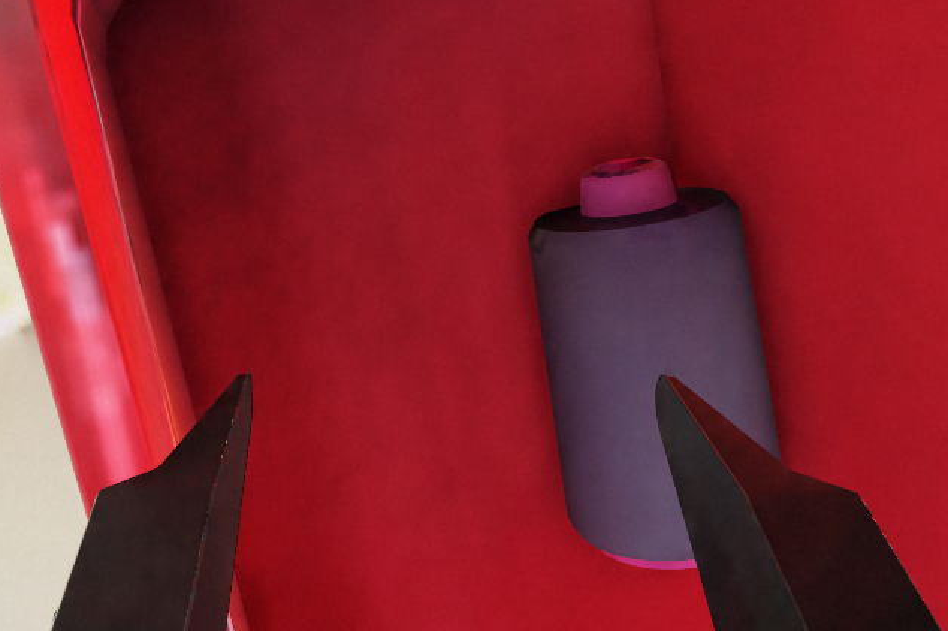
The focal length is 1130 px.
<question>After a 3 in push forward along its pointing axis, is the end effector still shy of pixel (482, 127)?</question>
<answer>yes</answer>
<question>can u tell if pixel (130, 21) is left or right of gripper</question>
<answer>left</answer>
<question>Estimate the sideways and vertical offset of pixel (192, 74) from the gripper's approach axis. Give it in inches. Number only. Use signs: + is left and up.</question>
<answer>(2.5, -0.6)</answer>
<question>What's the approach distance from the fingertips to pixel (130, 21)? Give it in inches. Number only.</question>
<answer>7.4</answer>
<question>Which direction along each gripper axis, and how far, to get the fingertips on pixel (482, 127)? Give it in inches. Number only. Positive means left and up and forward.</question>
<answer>(-0.9, -1.5, 7.9)</answer>
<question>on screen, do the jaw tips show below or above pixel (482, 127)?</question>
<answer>below</answer>
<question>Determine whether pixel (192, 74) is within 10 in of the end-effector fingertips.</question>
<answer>yes</answer>
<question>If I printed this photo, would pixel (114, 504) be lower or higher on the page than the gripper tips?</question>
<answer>lower</answer>
